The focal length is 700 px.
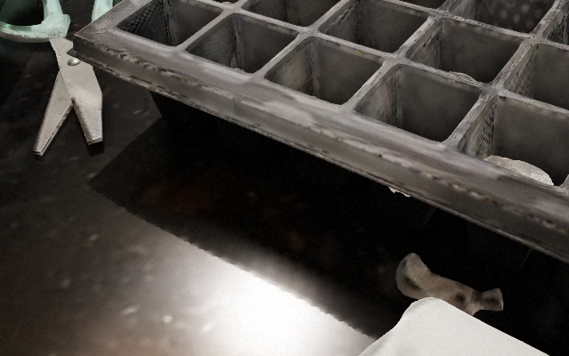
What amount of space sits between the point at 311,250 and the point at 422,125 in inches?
1.77

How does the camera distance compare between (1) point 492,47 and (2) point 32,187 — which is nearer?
(1) point 492,47

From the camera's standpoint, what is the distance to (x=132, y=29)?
0.700 ft

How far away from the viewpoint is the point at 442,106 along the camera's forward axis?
0.595 ft

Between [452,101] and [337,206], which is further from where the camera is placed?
[337,206]

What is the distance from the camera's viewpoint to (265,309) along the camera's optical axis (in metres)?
0.177

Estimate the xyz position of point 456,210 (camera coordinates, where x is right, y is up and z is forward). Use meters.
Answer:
(0.037, -0.007, 0.151)

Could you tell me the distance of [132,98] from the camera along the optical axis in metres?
0.247

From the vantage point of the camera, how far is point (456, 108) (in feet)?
0.588

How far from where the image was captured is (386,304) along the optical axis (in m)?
0.175

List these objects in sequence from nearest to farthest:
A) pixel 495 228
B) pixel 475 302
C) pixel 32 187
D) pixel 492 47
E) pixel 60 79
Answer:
pixel 495 228 < pixel 475 302 < pixel 492 47 < pixel 32 187 < pixel 60 79

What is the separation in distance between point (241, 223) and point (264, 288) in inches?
0.96

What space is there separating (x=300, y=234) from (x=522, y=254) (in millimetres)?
59

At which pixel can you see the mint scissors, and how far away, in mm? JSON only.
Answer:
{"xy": [71, 83], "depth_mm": 249}

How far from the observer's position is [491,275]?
7.07 inches

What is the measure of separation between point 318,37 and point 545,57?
0.061m

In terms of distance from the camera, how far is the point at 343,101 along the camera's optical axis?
20.0cm

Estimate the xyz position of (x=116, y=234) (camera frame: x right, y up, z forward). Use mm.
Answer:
(-48, -16, 199)
